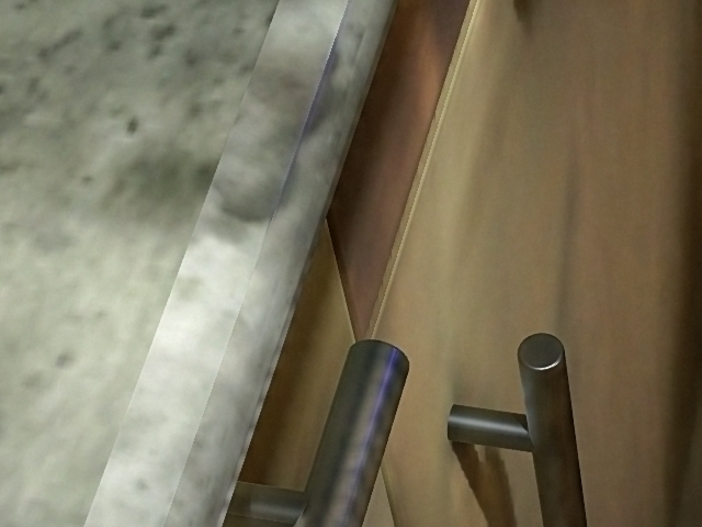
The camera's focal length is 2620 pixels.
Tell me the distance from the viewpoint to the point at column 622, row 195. 891 millimeters from the camera.
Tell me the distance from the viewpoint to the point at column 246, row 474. 509 millimeters from the camera.
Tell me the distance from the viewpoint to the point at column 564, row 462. 673 millimeters from the camera.
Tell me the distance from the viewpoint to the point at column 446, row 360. 666 millimeters from the camera.
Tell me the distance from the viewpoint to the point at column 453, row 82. 636 millimeters from the camera.
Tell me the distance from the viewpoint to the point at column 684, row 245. 1050 millimeters from the camera.
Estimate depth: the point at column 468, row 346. About 689 millimeters from the camera.
